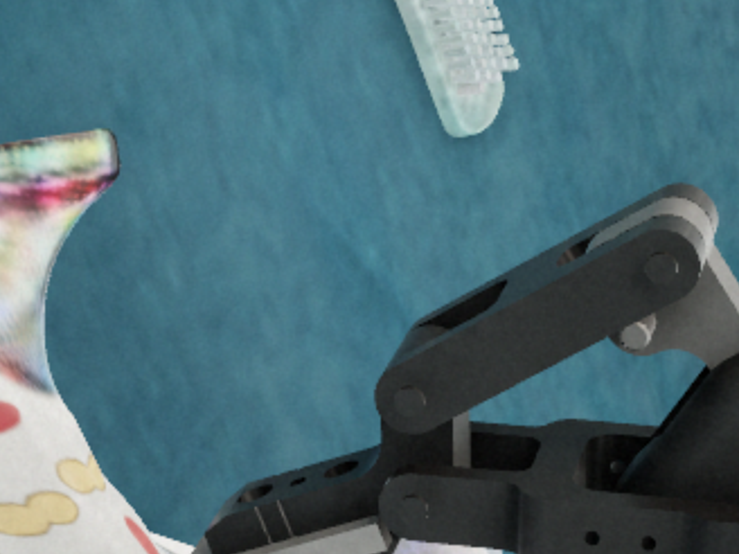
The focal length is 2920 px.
- Along the viewing direction, how far away is the point at x=487, y=23?
- Roughly 83 cm.
- camera distance: the point at x=39, y=82 less than the point at x=679, y=140? Answer yes or no.
- Yes.
- The point at x=679, y=140 and the light green brush near x=463, y=88: distance?
- Roughly 14 cm.
